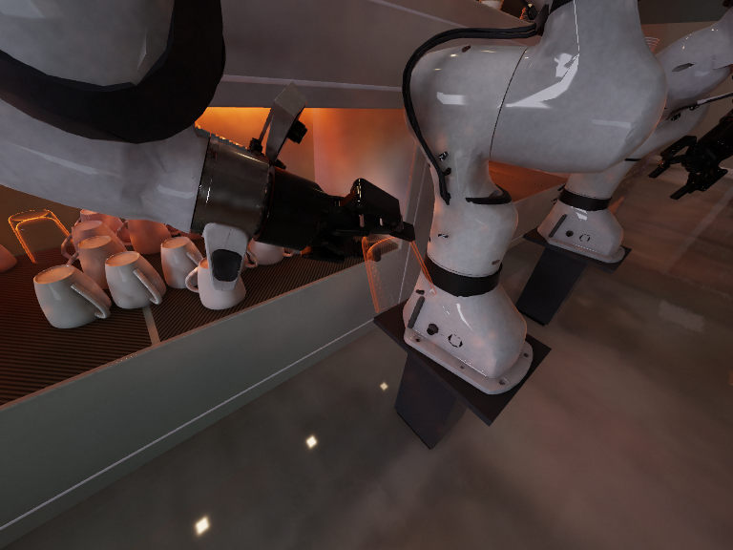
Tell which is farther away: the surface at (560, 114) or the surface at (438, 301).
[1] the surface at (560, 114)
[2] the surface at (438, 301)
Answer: 2
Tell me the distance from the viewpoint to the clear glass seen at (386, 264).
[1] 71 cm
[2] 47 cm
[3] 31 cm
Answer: 3
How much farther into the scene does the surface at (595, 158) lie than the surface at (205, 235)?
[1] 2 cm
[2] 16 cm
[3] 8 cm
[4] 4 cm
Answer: 4
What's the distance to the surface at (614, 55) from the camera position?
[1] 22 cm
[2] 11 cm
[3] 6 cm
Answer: 1
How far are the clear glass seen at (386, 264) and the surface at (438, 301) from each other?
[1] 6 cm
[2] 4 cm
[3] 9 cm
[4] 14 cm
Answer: 4
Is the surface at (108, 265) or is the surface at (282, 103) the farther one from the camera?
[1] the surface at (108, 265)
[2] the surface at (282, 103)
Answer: 1
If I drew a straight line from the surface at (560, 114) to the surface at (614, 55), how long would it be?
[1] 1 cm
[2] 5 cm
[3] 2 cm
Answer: 2
